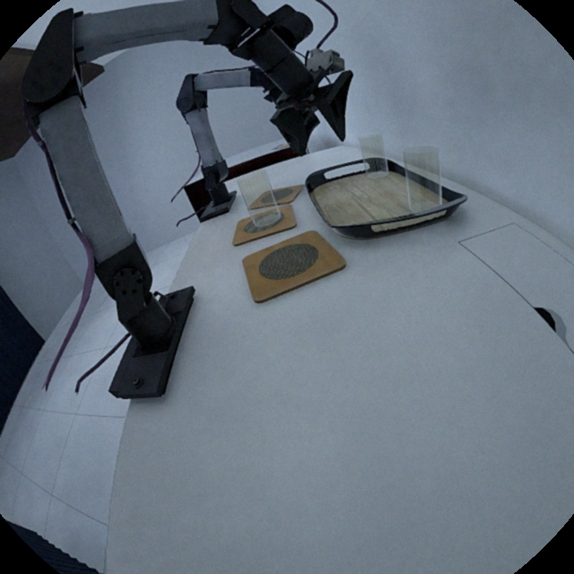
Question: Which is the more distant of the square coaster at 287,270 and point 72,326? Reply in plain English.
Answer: The square coaster at 287,270 lies farther out.

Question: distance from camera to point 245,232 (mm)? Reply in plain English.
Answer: 564 mm, roughly.

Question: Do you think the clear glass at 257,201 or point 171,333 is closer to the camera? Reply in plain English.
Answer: Going with point 171,333.

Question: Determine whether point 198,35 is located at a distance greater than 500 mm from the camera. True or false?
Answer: False

